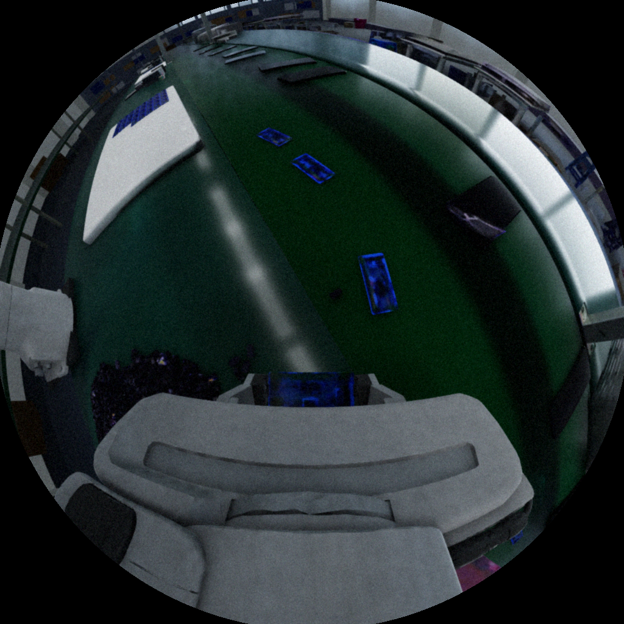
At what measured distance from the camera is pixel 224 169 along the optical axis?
10.36 inches

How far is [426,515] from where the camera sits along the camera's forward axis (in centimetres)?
4.1

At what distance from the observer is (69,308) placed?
0.223 meters

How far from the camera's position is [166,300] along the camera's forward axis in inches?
9.01

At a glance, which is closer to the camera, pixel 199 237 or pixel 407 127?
pixel 199 237

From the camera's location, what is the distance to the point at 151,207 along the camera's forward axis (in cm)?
26.3

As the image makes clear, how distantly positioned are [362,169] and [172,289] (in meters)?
0.295

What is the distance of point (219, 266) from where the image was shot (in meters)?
0.232

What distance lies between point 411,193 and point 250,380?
28.7 centimetres

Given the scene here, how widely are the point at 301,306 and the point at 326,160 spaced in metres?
0.214

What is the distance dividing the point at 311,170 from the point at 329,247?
0.397ft

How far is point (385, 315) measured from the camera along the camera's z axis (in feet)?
0.706

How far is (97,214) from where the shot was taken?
0.257 metres

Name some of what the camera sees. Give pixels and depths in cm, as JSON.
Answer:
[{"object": "white flat board", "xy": [137, 152], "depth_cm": 28.4}, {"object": "black rectangular slab", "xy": [475, 219], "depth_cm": 21.5}]

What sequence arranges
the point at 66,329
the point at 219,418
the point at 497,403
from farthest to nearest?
the point at 66,329 → the point at 497,403 → the point at 219,418

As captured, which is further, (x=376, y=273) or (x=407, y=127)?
(x=407, y=127)

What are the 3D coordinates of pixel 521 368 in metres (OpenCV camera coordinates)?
(0.280, 0.075, 0.190)

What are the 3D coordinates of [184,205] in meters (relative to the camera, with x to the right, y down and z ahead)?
(-0.185, -0.154, 0.255)
